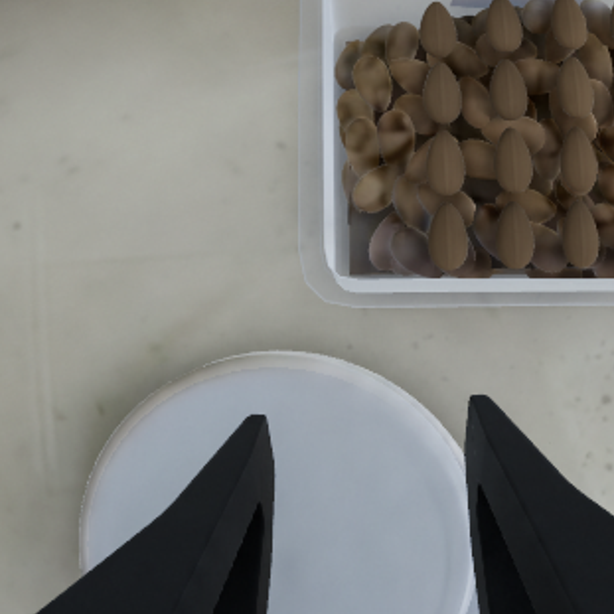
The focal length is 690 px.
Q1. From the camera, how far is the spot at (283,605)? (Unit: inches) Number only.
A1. 9

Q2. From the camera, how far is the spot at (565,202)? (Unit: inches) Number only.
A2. 9

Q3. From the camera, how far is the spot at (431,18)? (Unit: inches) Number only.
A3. 9

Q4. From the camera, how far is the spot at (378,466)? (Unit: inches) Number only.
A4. 9

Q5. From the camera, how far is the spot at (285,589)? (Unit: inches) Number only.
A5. 9

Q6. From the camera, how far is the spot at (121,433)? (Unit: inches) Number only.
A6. 9

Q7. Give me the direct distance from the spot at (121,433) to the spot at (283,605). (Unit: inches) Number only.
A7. 3

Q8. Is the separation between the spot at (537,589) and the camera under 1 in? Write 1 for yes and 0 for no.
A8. 0

